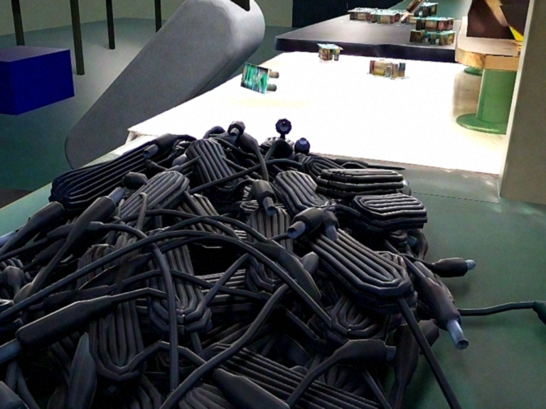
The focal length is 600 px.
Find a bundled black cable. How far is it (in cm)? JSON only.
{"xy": [113, 377], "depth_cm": 21.0}
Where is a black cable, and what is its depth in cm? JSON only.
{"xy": [268, 197], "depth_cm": 31.0}
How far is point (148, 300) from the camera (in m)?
0.249
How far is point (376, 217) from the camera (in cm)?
30.7
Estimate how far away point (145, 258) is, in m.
0.261
